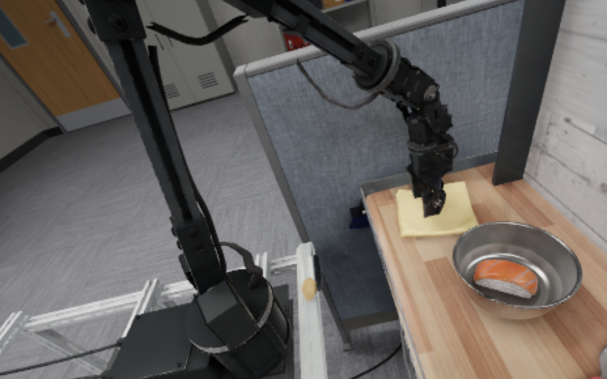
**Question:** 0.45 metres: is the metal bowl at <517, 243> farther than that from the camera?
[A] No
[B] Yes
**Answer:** [A]

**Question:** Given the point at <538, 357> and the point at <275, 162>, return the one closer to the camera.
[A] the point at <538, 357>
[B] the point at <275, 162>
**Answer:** [A]

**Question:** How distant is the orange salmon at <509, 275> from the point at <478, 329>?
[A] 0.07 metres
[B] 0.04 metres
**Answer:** [A]

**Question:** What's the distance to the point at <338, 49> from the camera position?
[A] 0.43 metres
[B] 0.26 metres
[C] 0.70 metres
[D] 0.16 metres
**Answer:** [B]

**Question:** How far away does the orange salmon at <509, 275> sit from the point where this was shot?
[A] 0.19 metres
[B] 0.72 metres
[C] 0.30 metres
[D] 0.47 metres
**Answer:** [C]

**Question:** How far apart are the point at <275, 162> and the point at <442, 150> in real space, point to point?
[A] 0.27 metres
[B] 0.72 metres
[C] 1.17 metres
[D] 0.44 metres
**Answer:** [A]

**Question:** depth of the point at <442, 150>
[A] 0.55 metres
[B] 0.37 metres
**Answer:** [B]

